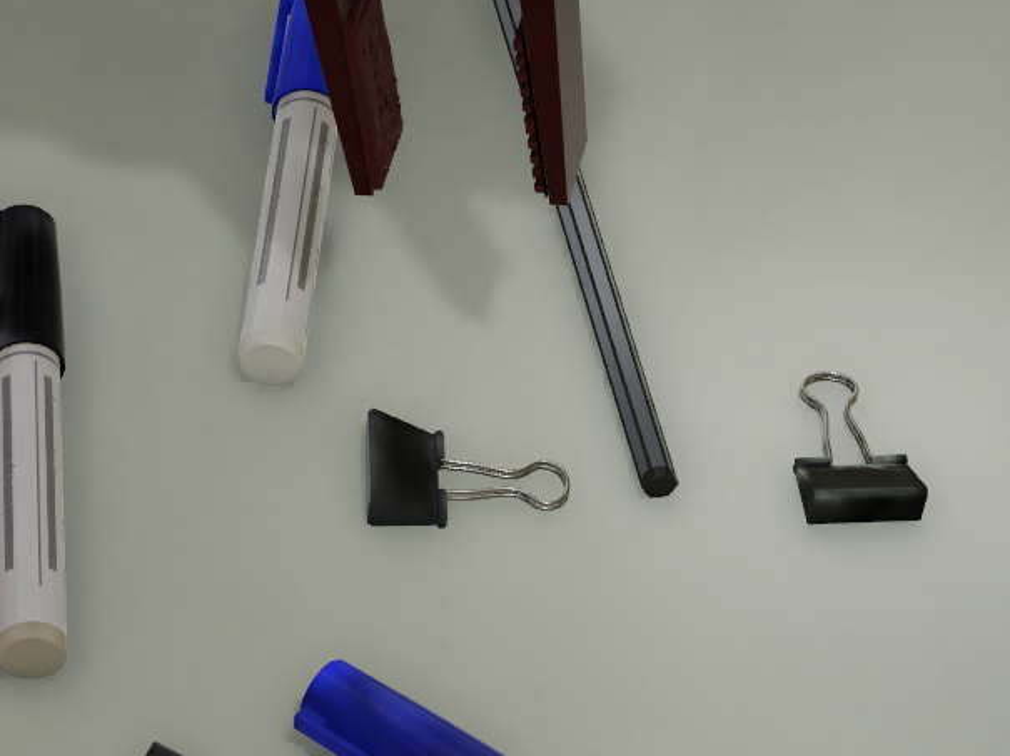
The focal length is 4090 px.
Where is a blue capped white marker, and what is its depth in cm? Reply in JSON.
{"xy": [292, 159], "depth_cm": 94.8}
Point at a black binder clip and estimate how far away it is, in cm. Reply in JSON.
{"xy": [418, 496], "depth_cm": 89.4}
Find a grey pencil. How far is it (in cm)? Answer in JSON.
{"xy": [655, 461], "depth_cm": 90.8}
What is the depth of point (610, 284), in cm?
94.5
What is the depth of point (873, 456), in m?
0.922
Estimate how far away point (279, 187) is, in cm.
94.2
